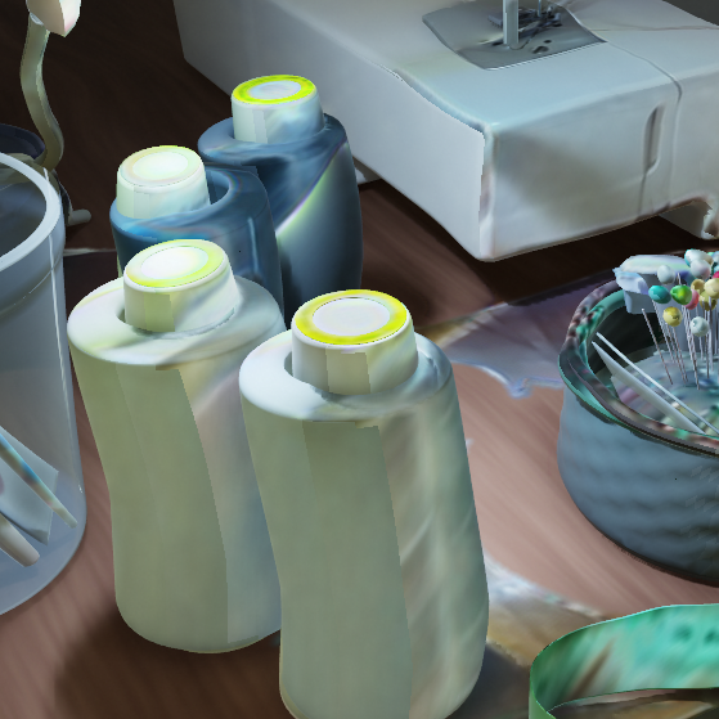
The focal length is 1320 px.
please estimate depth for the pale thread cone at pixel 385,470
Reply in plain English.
Close to 0.304 m.

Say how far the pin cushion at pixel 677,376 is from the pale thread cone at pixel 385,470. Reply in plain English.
Somewhere around 0.150 m.

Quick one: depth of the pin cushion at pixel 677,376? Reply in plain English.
Its depth is about 0.419 m.

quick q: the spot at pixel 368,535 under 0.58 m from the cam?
yes

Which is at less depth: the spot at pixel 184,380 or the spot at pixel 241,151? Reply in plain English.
The spot at pixel 184,380 is in front.

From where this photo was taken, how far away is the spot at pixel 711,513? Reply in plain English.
Roughly 0.379 m.

